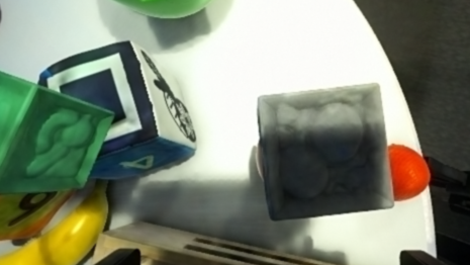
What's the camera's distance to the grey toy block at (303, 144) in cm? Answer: Looks like 10.5 centimetres.
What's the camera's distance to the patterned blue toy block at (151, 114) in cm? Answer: Looks like 15.9 centimetres.
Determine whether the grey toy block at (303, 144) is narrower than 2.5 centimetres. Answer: no
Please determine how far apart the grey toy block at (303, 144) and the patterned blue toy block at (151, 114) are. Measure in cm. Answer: approx 10.8 centimetres
